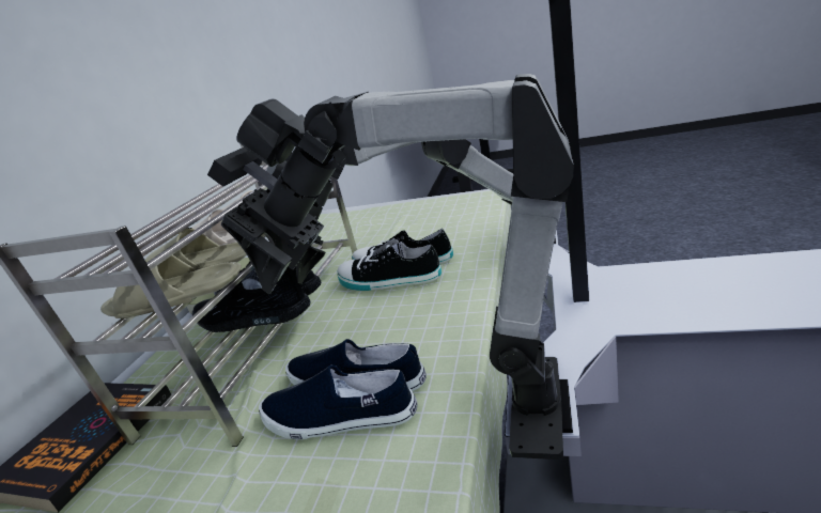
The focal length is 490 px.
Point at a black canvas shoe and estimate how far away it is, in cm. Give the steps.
Location: (397, 266)
Opposite edges: (337, 270), (438, 257)
Span in pixels = √((438 - 337)² + (270 - 257)²) = 102 px
Actual span ≈ 25.7 cm
Depth = focal length · actual span / span in pixels = 490 · 25.7 / 102 = 123.5 cm
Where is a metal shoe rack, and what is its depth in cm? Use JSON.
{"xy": [173, 328], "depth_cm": 69.1}
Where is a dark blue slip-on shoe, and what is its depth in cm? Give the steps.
Location: (357, 401)
Opposite edges: (332, 364), (341, 432)
Span in pixels = √((341 - 332)² + (432 - 364)²) = 69 px
Actual span ≈ 10.6 cm
Depth = focal length · actual span / span in pixels = 490 · 10.6 / 69 = 75.3 cm
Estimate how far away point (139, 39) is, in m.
1.221
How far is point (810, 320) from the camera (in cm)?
77.8
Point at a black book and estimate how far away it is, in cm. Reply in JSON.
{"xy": [63, 457], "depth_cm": 80.7}
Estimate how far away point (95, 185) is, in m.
1.065
